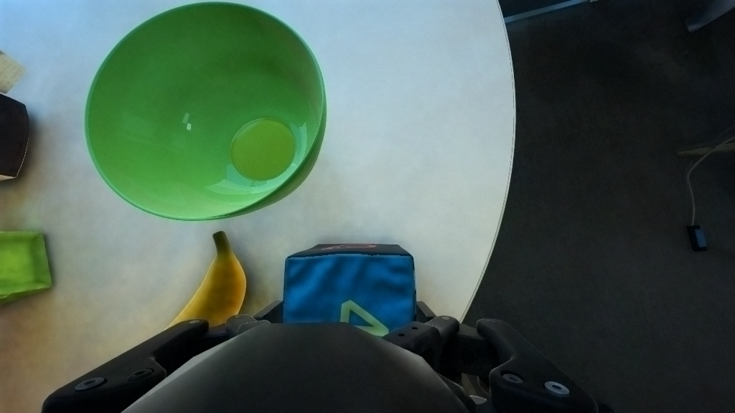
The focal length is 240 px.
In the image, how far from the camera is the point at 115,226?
0.749 ft

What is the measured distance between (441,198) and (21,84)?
451 millimetres

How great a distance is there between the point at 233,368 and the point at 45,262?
34.3 centimetres

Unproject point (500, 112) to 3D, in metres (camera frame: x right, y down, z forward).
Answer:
(0.135, -0.095, 0.240)

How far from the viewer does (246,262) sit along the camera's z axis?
0.223m

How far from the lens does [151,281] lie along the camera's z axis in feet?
0.726

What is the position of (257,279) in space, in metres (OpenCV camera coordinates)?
(-0.102, 0.068, 0.221)

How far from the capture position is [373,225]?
0.226 m

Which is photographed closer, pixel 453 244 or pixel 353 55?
pixel 453 244

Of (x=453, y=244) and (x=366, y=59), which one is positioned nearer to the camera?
(x=453, y=244)

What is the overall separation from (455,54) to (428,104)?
6.4 cm

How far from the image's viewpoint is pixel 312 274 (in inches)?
5.58

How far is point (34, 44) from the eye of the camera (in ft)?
0.835

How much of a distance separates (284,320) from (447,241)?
0.506 feet

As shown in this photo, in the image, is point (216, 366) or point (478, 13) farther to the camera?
point (478, 13)

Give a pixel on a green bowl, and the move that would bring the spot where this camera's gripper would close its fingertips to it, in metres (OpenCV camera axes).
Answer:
[238,150], offset (-0.114, -0.131, 0.061)

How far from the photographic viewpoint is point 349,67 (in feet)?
0.814

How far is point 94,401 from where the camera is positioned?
0.060 metres
